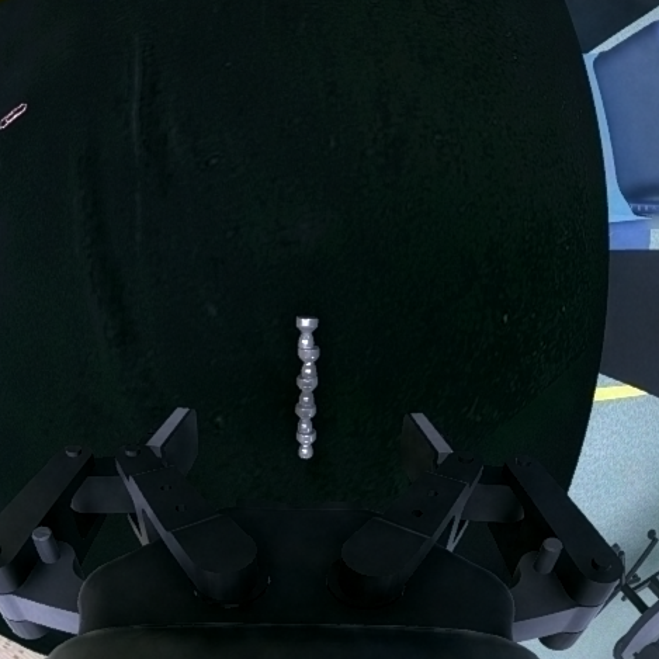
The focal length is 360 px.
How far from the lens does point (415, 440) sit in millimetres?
129

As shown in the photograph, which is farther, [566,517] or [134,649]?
[566,517]

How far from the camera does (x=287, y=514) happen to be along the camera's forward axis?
7.7 cm

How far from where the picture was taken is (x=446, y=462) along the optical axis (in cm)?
10.1

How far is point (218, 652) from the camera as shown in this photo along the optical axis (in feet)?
0.067

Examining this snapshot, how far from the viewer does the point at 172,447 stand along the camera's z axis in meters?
0.109

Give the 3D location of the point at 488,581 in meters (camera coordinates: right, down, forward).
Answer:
(0.032, 0.048, 0.055)

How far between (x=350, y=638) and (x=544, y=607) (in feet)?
0.192

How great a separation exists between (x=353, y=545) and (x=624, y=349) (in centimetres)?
40.0

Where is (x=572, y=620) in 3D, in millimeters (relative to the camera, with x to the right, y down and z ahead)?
(53, 61, 48)

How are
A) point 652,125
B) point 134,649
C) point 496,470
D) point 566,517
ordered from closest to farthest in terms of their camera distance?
point 134,649
point 566,517
point 496,470
point 652,125

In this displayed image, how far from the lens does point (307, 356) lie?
185 mm

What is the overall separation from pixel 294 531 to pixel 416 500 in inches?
1.10

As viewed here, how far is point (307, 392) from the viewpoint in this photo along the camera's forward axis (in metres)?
0.191

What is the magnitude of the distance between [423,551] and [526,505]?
0.133ft

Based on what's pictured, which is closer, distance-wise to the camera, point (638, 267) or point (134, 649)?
point (134, 649)

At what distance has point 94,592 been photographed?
4.3cm
